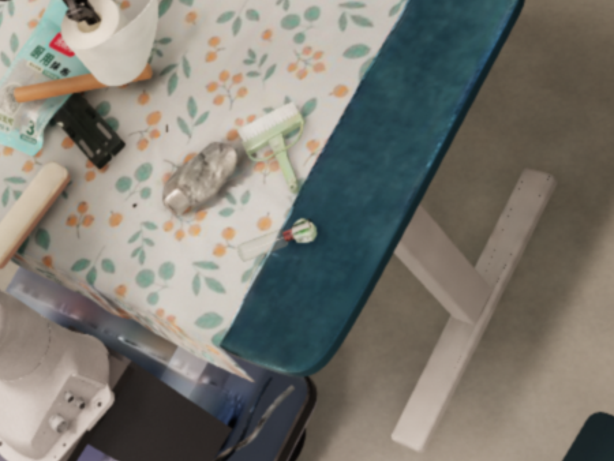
What is the depth value of the green brush at (261, 138)? Report lengths in metres. Answer in JSON. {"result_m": 2.44}
What is the depth value of the white toilet paper roll at (109, 38)? Report lengths in metres. Answer in JSON. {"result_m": 2.40}
What is the depth value of pixel (281, 98)? Report lengths in metres. Answer in JSON. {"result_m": 2.47}
What is the depth value of pixel (86, 94)? Report lengths in metres. Answer in JSON. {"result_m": 2.66}
